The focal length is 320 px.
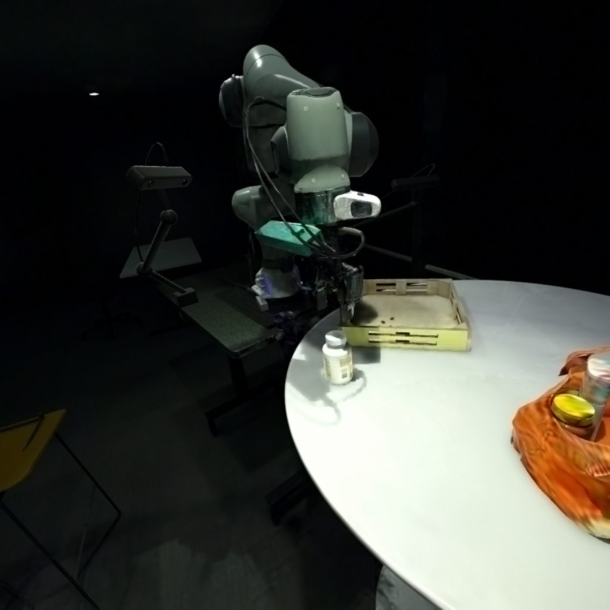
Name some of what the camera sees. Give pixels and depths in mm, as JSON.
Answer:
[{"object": "wooden tray", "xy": [446, 313], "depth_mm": 833}, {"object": "white container", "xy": [340, 355], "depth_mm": 594}, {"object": "bar stool", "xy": [14, 438], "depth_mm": 1152}]

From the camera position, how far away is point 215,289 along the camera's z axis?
1.471m

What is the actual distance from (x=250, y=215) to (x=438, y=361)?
73.7 cm

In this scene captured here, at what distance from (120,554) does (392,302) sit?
161.9cm

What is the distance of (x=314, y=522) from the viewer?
1.434 meters

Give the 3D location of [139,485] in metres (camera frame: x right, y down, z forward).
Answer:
(-0.899, 0.977, 1.719)

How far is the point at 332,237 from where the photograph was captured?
0.489 meters

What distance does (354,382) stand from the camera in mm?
630

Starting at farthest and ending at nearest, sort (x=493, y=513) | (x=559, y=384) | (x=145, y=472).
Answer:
(x=145, y=472) → (x=559, y=384) → (x=493, y=513)

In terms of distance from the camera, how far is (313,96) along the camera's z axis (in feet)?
1.349

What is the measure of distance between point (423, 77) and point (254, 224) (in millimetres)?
1002

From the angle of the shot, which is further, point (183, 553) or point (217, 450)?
point (217, 450)

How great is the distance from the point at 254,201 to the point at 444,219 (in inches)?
42.14

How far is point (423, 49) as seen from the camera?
51.68 inches

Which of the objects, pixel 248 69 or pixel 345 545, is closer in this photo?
pixel 248 69

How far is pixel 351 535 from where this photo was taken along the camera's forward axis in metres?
1.366

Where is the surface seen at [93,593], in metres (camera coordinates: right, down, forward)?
(-0.855, 1.163, 1.280)

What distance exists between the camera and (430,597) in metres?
0.321
